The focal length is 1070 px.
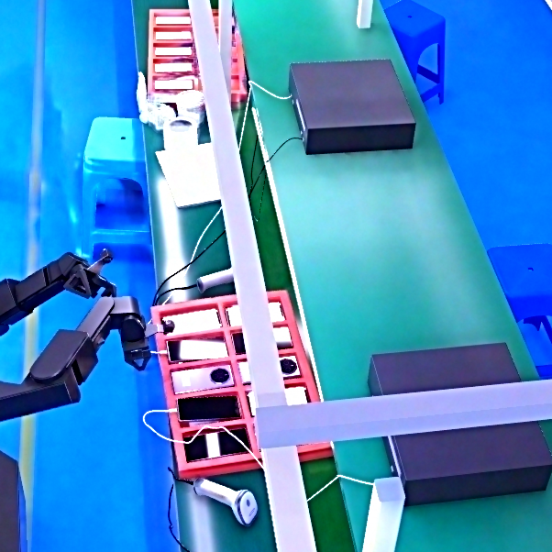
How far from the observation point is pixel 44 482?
3.579 m

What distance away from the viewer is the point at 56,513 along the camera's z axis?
349.8cm

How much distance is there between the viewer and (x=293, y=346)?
2.979m

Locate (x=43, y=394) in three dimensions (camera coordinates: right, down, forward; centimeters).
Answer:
(-51.9, 26.4, 243.0)

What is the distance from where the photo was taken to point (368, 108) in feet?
9.569

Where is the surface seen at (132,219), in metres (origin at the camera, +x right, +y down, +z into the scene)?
(-0.604, -0.239, 4.519)

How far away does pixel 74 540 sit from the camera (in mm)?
3432

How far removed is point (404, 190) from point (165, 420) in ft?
4.625

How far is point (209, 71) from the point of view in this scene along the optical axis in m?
2.028

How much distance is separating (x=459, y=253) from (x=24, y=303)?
1.214 m

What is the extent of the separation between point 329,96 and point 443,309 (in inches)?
30.28

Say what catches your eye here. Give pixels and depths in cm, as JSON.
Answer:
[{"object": "barcode scanner", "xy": [245, 510], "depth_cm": 257.1}, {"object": "red compartment tray", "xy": [204, 465], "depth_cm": 268.2}, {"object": "computer", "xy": [374, 102], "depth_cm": 294.0}]

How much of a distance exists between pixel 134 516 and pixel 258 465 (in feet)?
3.055

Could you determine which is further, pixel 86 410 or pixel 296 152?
pixel 86 410

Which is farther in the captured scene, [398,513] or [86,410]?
[86,410]

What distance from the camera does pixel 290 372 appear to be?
2.914m

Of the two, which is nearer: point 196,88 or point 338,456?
point 338,456

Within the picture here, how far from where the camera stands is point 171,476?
11.855ft
